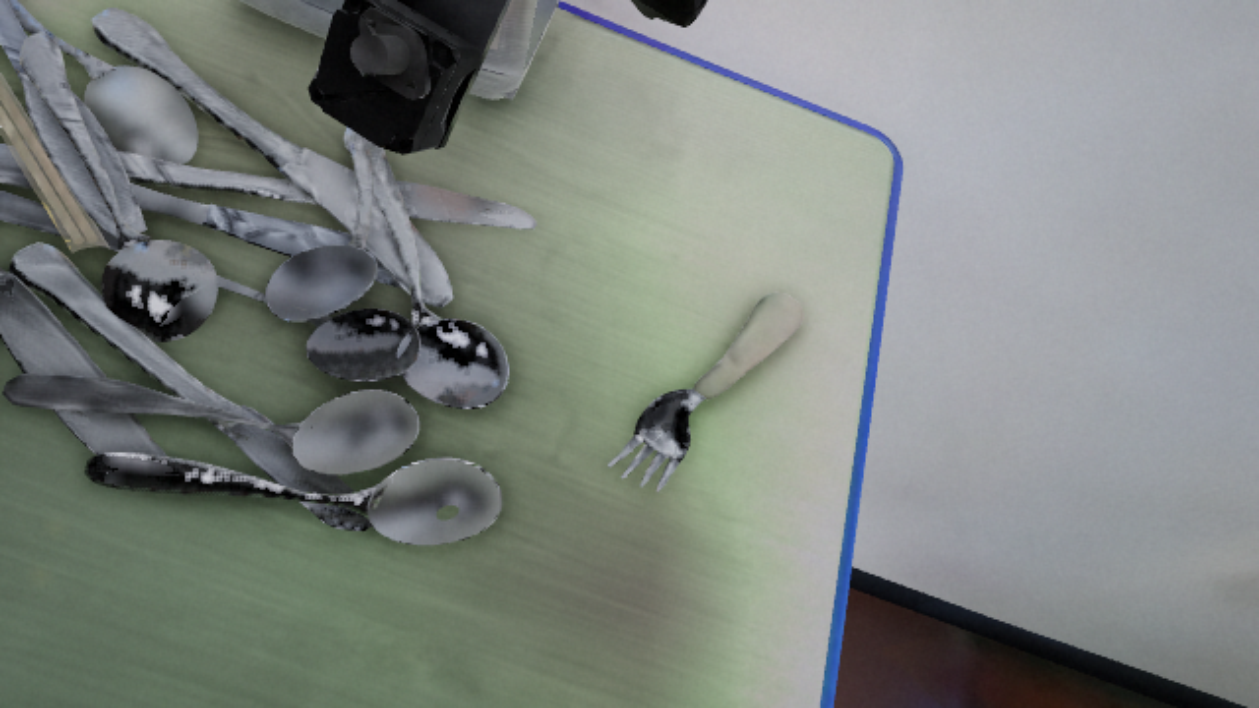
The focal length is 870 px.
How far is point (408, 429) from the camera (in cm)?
37.7
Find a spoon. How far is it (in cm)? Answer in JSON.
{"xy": [404, 520], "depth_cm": 36.1}
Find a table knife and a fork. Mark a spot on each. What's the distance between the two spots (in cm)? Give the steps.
Table knife: at (327, 185), depth ≈ 42.0 cm
Fork: at (768, 327), depth ≈ 44.5 cm
Offset in the image plane ≈ 22.6 cm
Depth offset = 44.5 - 42.0 = 2.5 cm
Distance = sqrt(offset in the image plane^2 + depth offset^2) = sqrt(22.6^2 + 2.5^2) = 22.7 cm
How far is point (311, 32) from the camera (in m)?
0.459
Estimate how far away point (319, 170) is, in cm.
42.3
